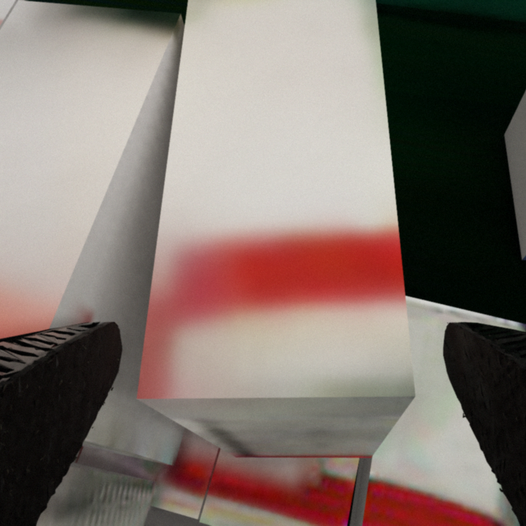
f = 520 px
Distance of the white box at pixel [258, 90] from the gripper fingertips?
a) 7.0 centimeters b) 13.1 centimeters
a)

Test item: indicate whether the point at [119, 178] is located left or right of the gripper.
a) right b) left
b)

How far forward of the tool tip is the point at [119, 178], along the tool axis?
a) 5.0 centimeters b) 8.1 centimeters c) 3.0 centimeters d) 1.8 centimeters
c)

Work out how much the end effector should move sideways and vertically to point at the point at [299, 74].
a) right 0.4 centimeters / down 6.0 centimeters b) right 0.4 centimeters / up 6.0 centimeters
b)

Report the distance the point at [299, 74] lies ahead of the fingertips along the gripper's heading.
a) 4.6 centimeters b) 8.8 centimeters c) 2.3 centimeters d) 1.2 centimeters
a)

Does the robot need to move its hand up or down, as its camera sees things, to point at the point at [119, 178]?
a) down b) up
b)

